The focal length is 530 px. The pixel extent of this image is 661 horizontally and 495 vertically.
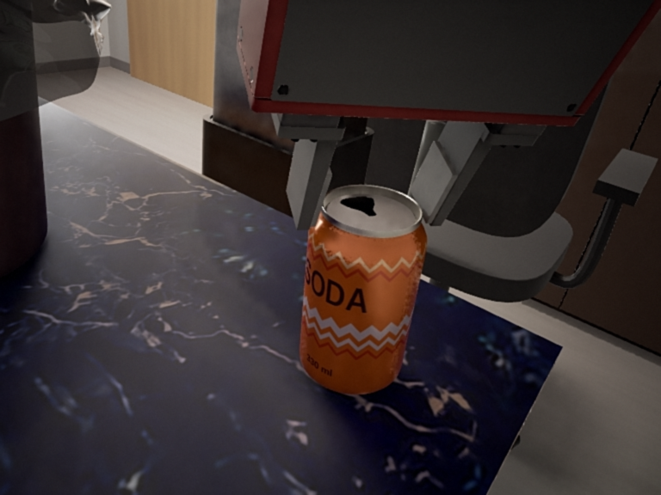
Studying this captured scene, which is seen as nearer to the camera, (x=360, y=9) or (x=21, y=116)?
(x=360, y=9)

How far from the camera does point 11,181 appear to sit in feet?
1.150

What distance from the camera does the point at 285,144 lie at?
0.598m

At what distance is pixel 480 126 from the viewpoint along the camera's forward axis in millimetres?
245

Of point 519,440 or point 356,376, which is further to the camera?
point 519,440

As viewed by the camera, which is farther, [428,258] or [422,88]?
[428,258]

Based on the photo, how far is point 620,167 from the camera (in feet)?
3.325

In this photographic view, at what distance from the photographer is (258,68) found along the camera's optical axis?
0.181 metres

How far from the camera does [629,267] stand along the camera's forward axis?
1.584 metres

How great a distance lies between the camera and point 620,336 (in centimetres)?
173.2

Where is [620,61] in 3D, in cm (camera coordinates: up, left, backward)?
(7.6, -11.9, -21.9)

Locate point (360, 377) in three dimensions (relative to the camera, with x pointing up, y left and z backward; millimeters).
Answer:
(-75, -17, -309)

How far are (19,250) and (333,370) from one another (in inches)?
9.51

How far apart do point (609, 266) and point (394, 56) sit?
5.413ft

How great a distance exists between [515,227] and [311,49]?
2.732 ft

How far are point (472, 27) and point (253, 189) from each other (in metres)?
0.472

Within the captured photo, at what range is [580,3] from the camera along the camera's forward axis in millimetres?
192
